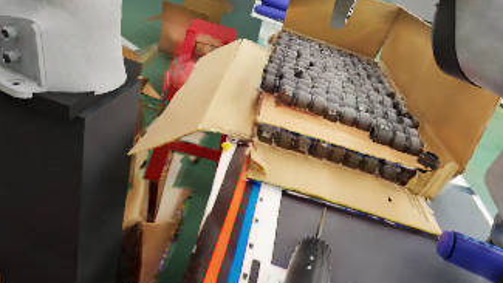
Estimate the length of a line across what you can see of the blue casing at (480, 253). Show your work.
Actual size ≈ 3.2 cm
Edge pixels: (473, 273), (484, 242)
Size in the image = sqrt((484 - 473)^2 + (273 - 242)^2) = 33 px
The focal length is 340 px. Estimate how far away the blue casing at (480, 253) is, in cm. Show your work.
Distance from the camera = focal length * actual size / size in the image = 340 * 3.2 / 33 = 33.0 cm
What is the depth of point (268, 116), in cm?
46.6
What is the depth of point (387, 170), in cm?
46.2
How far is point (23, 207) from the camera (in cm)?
50.8
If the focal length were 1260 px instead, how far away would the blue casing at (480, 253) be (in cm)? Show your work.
Distance from the camera = focal length * actual size / size in the image = 1260 * 3.2 / 33 = 122.2 cm
